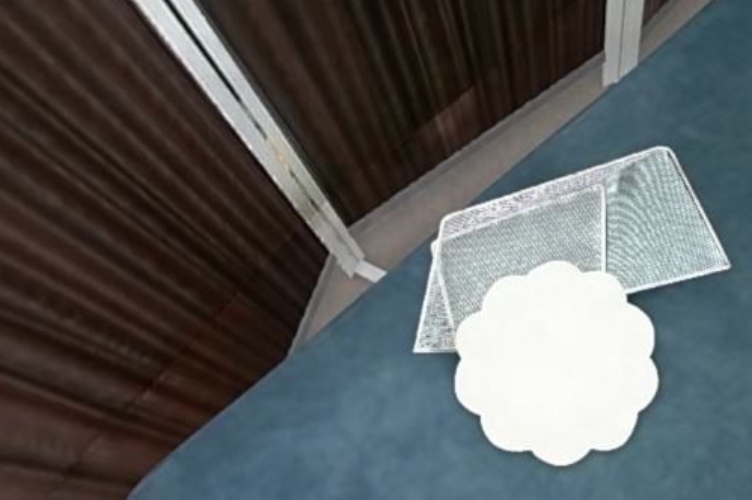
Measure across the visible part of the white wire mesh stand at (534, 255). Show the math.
True span ≈ 23.4 cm
Edges: (426, 289), (700, 204)
Span in the image = √((700 − 426)² + (289 − 204)²) = 287 px
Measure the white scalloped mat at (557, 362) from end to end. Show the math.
True span ≈ 17.4 cm
Edges: (458, 397), (653, 330)
Span in the image = √((653 − 458)² + (397 − 330)²) = 206 px
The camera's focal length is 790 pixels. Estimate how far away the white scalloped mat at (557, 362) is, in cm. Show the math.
Depth = focal length × true span ÷ span in the image = 790 × 17.4 ÷ 206 = 66.7 cm
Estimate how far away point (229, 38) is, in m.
0.933
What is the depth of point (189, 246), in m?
1.008
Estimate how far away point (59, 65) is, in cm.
73.2
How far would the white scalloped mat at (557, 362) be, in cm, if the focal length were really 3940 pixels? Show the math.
Depth = focal length × true span ÷ span in the image = 3940 × 17.4 ÷ 206 = 332.8 cm
